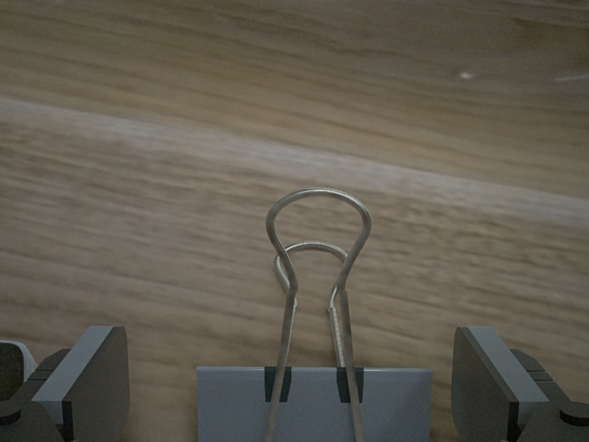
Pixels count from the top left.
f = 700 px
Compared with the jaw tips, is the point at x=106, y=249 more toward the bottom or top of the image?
Top

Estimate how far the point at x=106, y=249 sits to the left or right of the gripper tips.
5.2 cm to the left

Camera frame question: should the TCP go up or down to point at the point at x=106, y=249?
Up

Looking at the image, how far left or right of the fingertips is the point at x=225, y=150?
2.0 cm to the left

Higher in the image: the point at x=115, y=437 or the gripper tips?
The gripper tips

